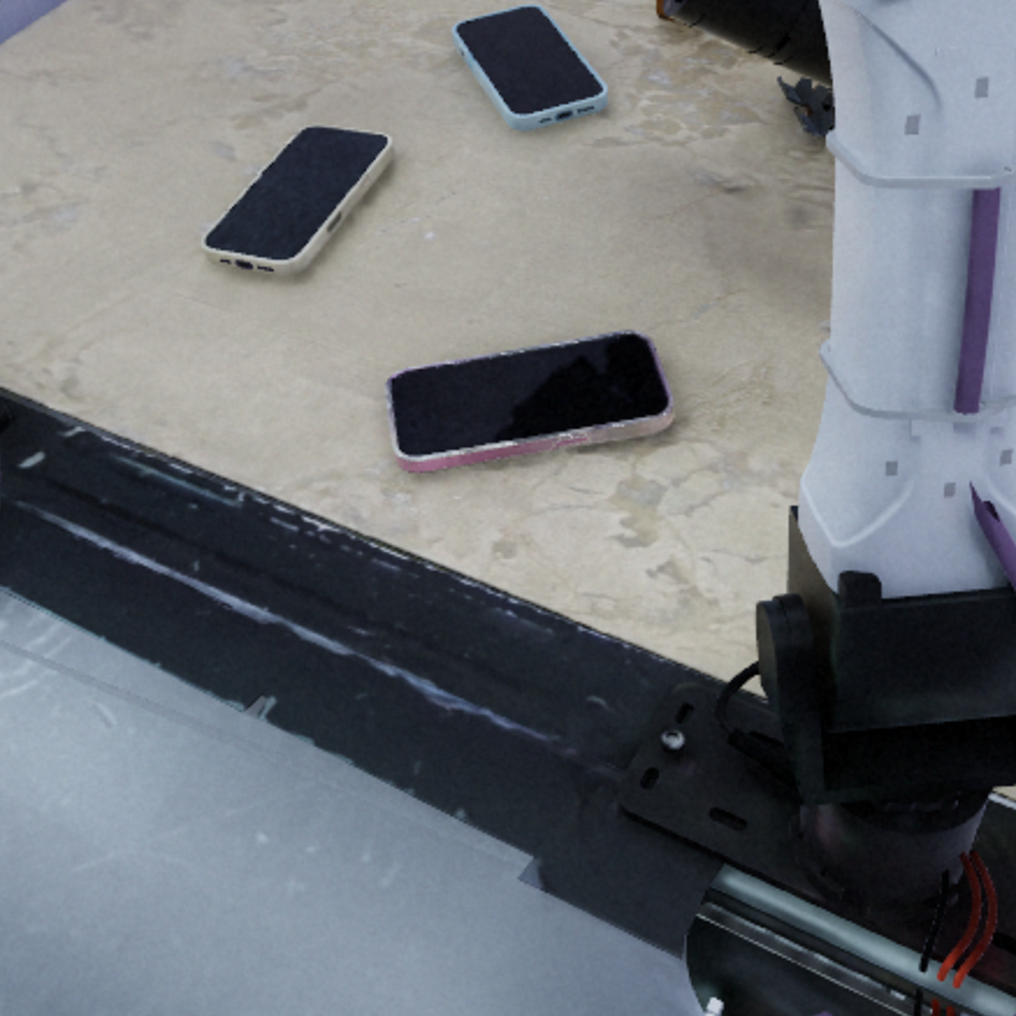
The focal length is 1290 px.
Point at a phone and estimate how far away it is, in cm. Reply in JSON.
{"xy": [298, 205], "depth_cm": 84.5}
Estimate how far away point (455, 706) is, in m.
0.57
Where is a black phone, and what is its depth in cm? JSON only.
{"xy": [509, 423], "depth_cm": 68.6}
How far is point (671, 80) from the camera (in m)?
0.93
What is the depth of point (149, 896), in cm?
52.4
